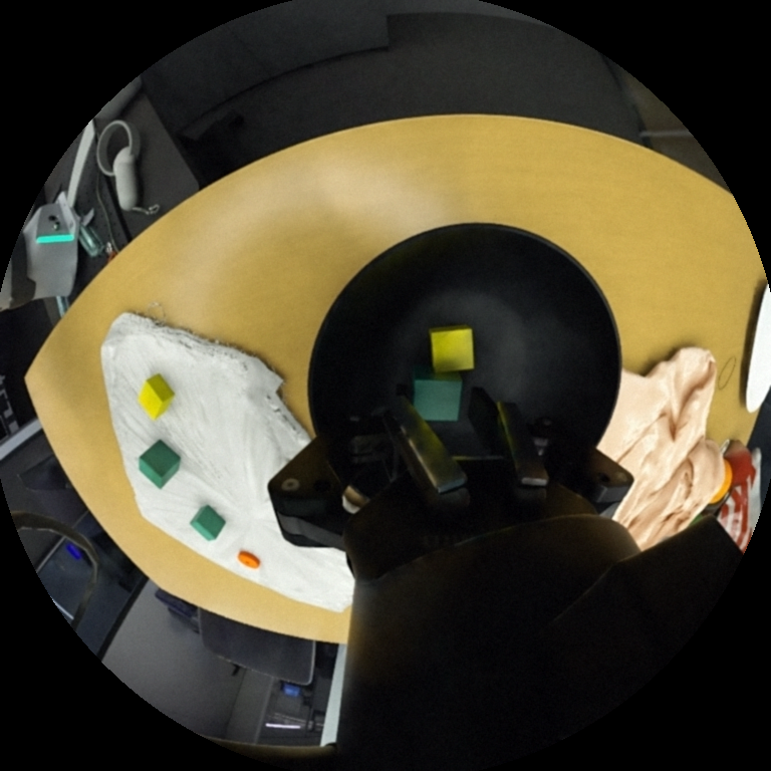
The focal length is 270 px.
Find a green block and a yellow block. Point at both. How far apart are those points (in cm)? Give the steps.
Green block: pixel (427, 388), depth ≈ 16.2 cm
Yellow block: pixel (449, 356), depth ≈ 16.7 cm
Difference across the image ≈ 2.4 cm
Depth difference = 16.7 - 16.2 = 0.5 cm
Total distance = √(difference across the image² + depth difference²) = √(2.4² + 0.5²) = 2.5 cm
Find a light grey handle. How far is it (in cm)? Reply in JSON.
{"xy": [135, 204], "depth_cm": 20.4}
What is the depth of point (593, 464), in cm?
8.3
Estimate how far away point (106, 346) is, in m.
0.195
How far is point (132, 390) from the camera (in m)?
0.221
